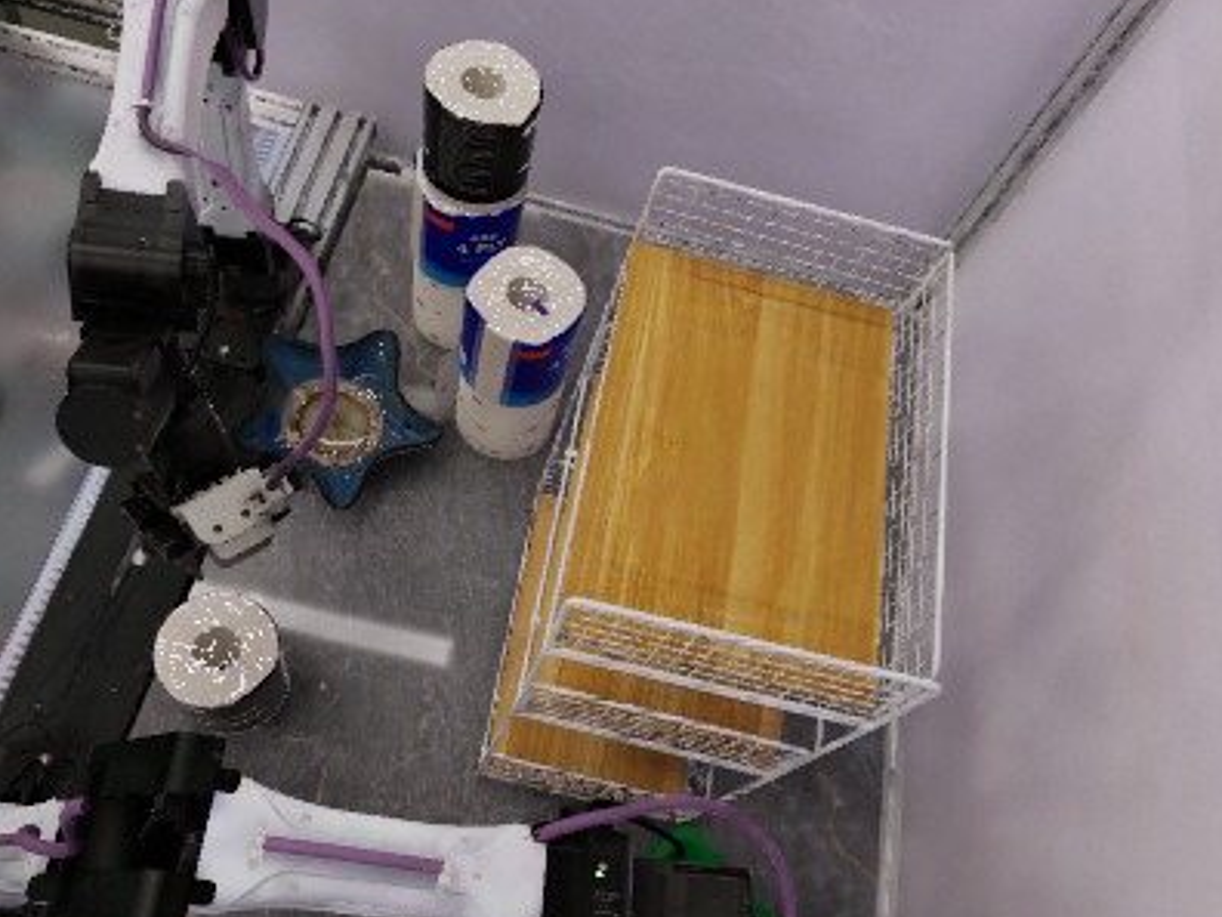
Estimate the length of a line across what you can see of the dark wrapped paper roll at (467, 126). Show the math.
True size ~ 10.0 cm
Edges: (422, 126), (536, 126)
Size in pixels = 536 - 422 = 114 px
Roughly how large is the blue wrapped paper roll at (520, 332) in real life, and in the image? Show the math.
True size ~ 14.9 cm
Edges: (513, 407), (530, 247)
Size in pixels = sqrt((530 - 513)**2 + (407 - 247)**2) = 161 px
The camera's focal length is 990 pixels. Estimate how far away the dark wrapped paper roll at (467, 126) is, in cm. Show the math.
Distance = focal length * true size / size in pixels = 990 * 10.0 / 114 = 86.8 cm
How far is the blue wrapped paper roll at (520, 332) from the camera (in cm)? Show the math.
Distance = focal length * true size / size in pixels = 990 * 14.9 / 161 = 91.6 cm
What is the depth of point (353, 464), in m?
1.029
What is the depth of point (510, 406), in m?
0.960
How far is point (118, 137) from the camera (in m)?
0.632
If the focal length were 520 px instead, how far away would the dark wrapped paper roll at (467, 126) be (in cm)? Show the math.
Distance = focal length * true size / size in pixels = 520 * 10.0 / 114 = 45.6 cm
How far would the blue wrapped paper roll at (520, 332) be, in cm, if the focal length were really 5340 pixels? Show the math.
Distance = focal length * true size / size in pixels = 5340 * 14.9 / 161 = 494.2 cm
